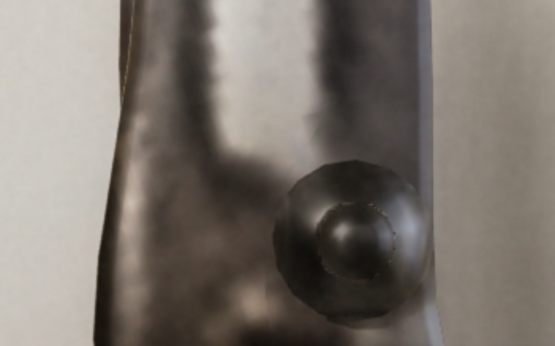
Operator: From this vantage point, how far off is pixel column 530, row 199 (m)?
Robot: ~0.140 meters.
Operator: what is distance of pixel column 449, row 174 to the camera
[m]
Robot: ~0.140 meters.
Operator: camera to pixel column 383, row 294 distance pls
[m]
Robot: ~0.084 meters.
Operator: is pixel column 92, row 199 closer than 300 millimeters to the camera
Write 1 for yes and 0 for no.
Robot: 1
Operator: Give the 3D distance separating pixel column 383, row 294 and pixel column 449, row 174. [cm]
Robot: ~5.8 centimeters.
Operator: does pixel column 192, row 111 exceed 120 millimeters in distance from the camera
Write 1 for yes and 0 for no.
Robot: 0
